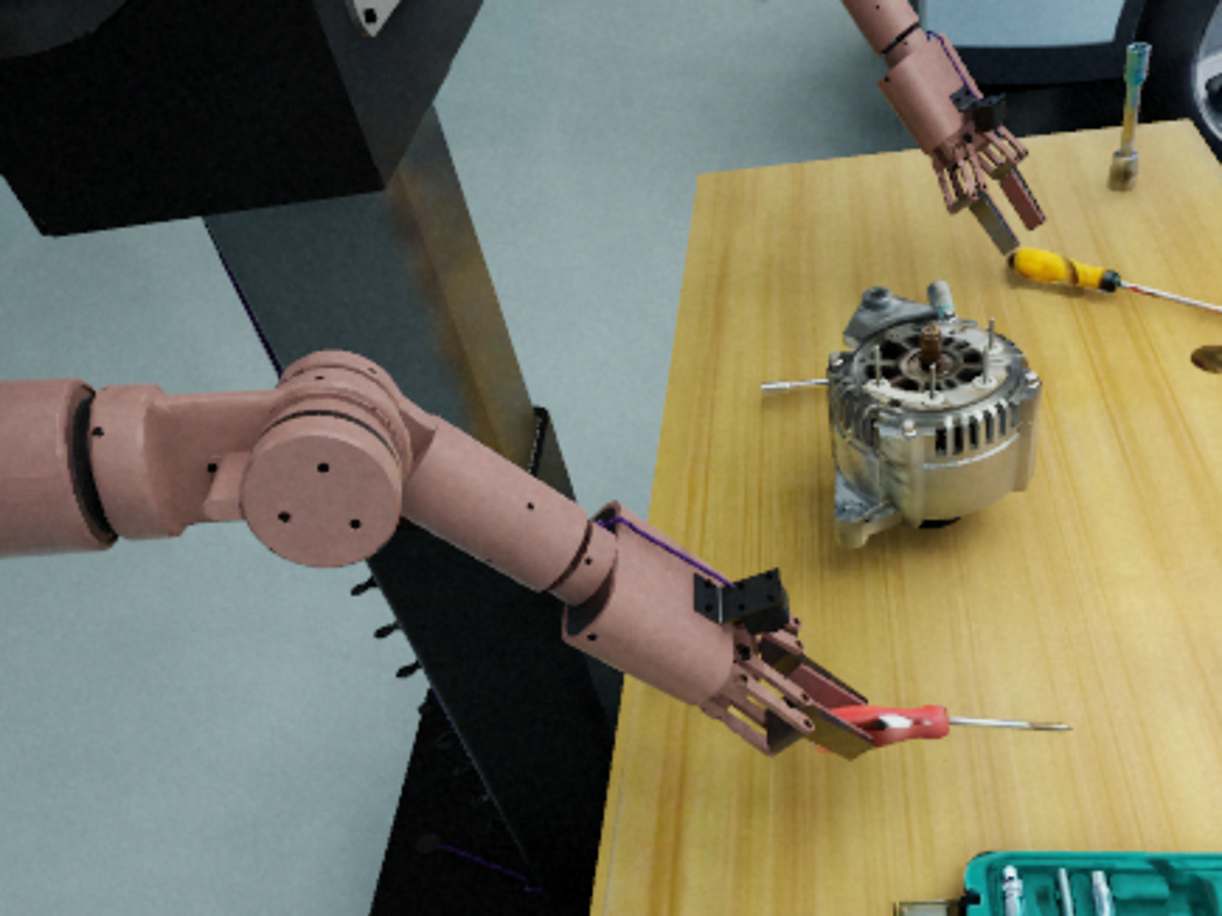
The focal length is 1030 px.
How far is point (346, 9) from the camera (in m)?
0.466
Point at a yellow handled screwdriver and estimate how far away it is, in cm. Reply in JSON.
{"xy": [1066, 271], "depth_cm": 100.0}
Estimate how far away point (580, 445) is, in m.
2.316
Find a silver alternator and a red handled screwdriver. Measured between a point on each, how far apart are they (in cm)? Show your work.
Silver alternator: pixel (942, 366), depth ≈ 73.1 cm
Red handled screwdriver: pixel (877, 723), depth ≈ 61.0 cm
Difference across the image ≈ 24.8 cm
Depth difference = 73.1 - 61.0 = 12.1 cm
Straight-line distance = √(difference across the image² + depth difference²) = √(24.8² + 12.1²) = 27.6 cm
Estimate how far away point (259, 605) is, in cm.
209.1
